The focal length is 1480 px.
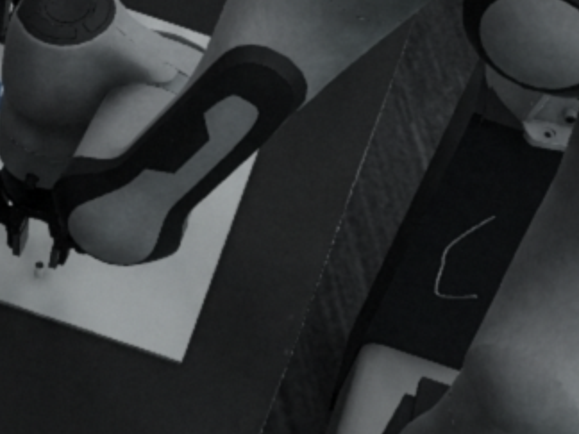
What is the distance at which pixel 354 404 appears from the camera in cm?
198.2

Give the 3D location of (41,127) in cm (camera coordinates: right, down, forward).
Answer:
(-18.8, -6.8, 112.4)

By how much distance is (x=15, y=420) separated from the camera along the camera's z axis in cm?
131.2

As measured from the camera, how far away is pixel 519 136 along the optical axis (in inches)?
63.09

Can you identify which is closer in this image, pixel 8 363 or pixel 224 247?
pixel 8 363

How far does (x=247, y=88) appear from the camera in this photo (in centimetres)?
93.5

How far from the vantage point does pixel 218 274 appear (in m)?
1.44

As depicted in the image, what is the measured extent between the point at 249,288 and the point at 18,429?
0.26 m

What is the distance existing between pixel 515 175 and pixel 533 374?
708mm

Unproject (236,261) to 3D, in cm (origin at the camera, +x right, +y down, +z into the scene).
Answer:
(-5.1, 4.4, 144.7)

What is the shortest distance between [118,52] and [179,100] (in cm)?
12.2

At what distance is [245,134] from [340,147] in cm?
59.1

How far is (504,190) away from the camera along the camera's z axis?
1705mm

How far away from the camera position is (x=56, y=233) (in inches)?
50.65

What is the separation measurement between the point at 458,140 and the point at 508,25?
2.923 ft

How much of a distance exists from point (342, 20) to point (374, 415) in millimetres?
1135

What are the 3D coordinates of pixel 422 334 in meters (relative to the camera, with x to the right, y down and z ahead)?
(0.178, 0.158, 1.991)

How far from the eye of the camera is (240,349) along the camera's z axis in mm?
1395

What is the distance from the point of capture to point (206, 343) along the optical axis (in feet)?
4.56
